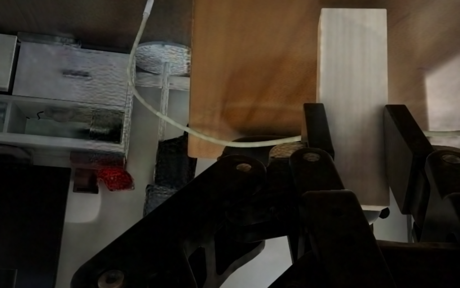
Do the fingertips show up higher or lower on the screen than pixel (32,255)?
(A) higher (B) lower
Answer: A
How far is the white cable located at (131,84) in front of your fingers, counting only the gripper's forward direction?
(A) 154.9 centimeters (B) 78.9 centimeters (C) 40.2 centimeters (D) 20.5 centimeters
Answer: D
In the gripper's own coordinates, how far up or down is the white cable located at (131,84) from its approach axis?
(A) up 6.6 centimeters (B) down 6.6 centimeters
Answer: B
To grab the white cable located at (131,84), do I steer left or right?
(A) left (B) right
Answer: A
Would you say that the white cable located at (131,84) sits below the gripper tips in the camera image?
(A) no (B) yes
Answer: A
